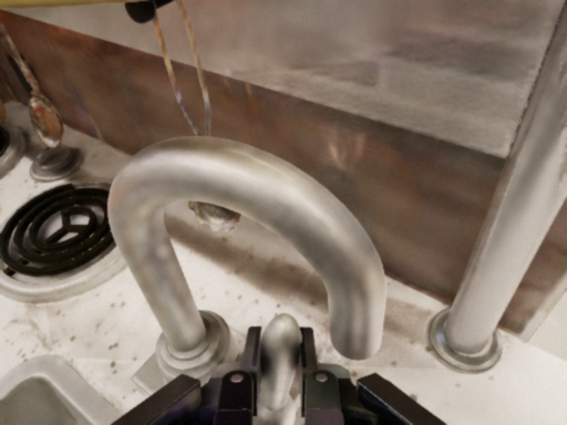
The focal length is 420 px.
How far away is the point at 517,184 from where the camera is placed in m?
0.165

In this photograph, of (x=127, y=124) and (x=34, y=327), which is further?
(x=127, y=124)

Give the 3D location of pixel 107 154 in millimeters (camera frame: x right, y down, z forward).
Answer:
(-186, -62, 444)

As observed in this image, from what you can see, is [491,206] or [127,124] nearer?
[491,206]

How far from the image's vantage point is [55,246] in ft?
1.095

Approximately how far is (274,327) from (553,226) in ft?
0.484

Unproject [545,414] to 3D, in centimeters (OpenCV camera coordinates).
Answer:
(14.8, 11.4, 23.7)

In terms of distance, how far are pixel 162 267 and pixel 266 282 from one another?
16.3 centimetres

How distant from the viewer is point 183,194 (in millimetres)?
114

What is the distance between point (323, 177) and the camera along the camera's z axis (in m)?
0.288

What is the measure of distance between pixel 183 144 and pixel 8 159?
41.7cm

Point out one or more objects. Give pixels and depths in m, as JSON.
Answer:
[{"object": "hob knob", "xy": [51, 163], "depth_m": 0.421}, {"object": "hanging utensil", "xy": [49, 132], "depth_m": 0.361}, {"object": "tap spout", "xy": [133, 207], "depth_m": 0.127}]

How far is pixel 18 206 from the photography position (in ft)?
1.305

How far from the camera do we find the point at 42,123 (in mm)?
362

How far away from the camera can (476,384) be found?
0.823 ft

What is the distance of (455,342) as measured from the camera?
25.4cm

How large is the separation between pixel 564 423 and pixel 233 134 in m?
0.275

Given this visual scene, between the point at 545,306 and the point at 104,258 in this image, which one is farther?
the point at 104,258
